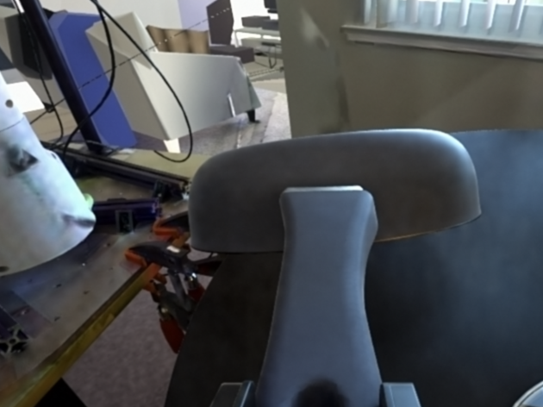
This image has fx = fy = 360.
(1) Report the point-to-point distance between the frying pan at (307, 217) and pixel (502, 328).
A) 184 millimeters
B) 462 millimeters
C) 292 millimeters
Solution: C
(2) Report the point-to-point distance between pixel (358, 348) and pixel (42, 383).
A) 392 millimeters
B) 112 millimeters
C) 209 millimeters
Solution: A
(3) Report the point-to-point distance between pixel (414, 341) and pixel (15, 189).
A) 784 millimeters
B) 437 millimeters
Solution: B
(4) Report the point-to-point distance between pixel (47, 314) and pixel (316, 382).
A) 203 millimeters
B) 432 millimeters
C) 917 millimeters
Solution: B
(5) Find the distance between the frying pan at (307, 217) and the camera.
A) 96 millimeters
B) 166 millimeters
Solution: B
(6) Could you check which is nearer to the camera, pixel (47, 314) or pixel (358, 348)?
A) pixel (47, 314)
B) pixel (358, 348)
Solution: B
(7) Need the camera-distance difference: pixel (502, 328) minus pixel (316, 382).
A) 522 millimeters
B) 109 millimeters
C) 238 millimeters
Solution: C
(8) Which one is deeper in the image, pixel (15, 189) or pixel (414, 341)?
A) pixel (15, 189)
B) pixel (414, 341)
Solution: A
